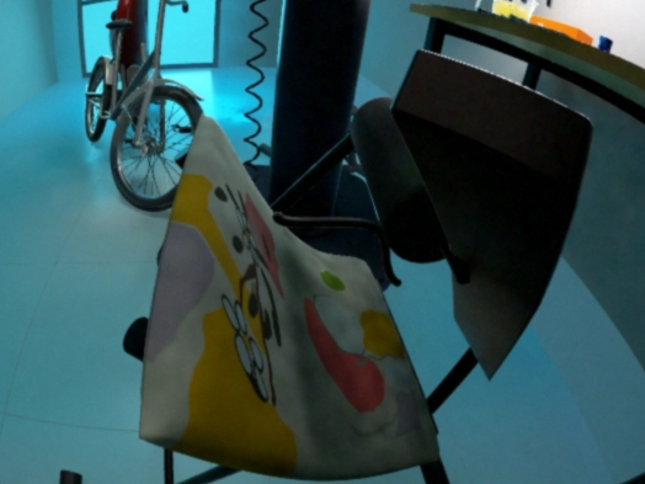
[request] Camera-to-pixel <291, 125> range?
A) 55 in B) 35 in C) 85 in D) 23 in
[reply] D
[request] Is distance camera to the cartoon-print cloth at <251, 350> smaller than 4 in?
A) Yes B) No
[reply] B
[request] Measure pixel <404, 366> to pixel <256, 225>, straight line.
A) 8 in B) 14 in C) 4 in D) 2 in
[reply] A
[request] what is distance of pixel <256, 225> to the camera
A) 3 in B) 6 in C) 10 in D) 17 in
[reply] C
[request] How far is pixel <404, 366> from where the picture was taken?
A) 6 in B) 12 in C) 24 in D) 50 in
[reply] B
